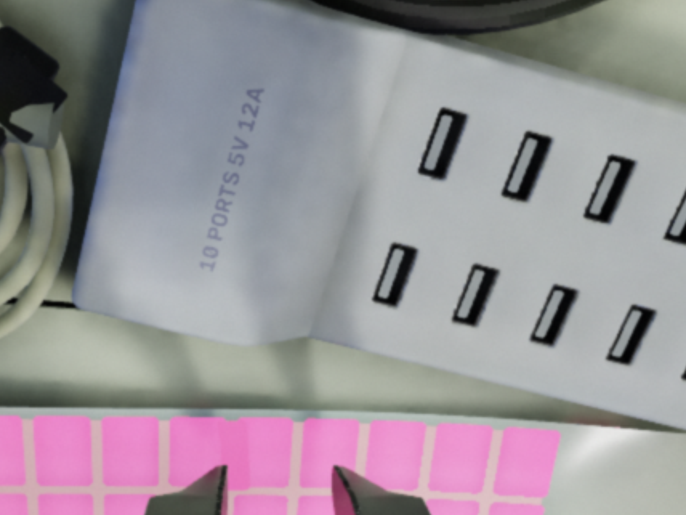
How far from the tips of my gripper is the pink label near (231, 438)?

About 1.5 cm.

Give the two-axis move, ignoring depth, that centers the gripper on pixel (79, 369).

Jog 4.5 cm to the left and 2.2 cm up.

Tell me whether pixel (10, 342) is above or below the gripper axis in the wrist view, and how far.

Moving 2.9 cm up aligns it.

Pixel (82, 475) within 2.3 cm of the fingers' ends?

nope

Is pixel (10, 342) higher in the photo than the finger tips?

Yep.

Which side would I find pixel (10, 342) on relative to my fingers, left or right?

Hmm, left.

